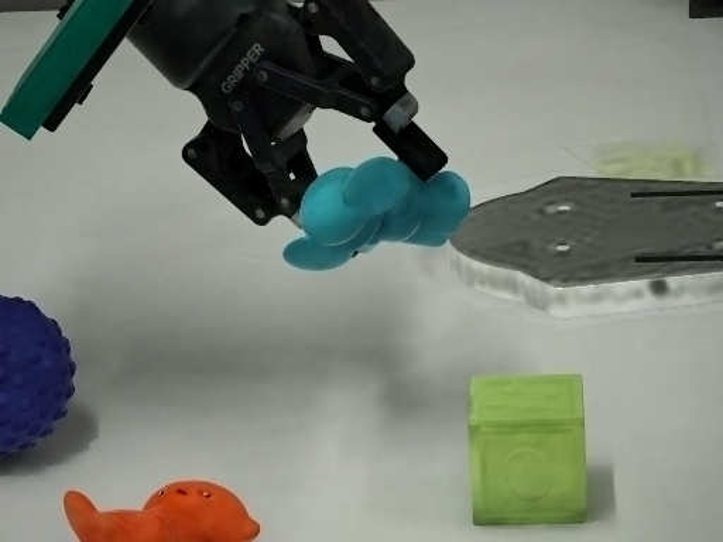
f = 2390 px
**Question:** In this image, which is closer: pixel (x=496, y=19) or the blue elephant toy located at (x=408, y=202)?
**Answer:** The blue elephant toy located at (x=408, y=202).

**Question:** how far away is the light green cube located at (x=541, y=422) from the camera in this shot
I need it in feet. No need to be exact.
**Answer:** 4 feet.

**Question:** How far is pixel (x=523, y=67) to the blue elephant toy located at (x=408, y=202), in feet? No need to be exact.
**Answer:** 2 feet.

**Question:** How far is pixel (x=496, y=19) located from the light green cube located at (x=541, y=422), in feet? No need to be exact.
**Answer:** 3 feet.

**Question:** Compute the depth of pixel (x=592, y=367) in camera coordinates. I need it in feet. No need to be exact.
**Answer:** 4 feet.

